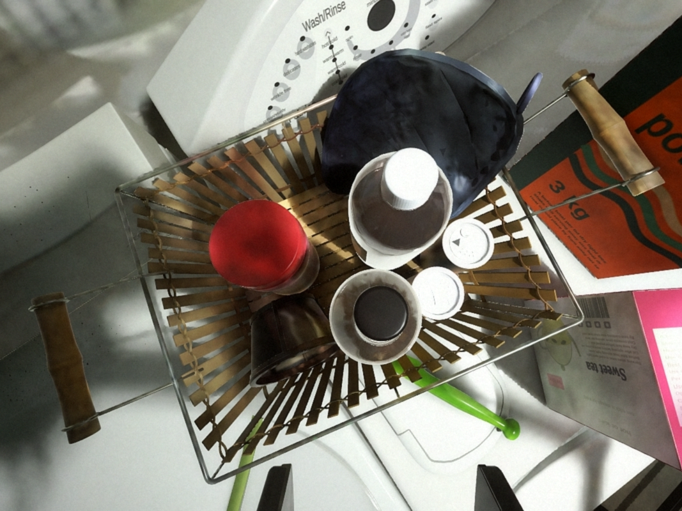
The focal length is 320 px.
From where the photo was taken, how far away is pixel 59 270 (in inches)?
13.29

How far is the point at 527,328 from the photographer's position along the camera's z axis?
352 millimetres

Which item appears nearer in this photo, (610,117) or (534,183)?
(610,117)

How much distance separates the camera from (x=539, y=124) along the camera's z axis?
0.392 m

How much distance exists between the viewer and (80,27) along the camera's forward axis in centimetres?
47.1

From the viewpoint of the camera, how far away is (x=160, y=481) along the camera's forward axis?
0.347 metres

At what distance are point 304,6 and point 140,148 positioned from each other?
210 mm

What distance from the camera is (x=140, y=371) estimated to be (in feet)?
1.195

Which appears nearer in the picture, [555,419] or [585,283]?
[555,419]

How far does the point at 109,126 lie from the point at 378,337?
35.7 centimetres

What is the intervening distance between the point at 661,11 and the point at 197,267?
2.173 ft

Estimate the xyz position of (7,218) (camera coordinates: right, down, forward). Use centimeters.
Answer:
(-33.0, -3.7, 32.5)

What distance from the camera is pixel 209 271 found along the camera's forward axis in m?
0.328

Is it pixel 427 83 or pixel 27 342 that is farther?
pixel 27 342

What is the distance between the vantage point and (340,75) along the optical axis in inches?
13.27

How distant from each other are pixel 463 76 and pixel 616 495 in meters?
1.603

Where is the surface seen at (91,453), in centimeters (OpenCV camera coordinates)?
(-27.0, 21.5, 35.2)

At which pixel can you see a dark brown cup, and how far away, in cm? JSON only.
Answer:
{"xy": [276, 350], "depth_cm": 26.1}
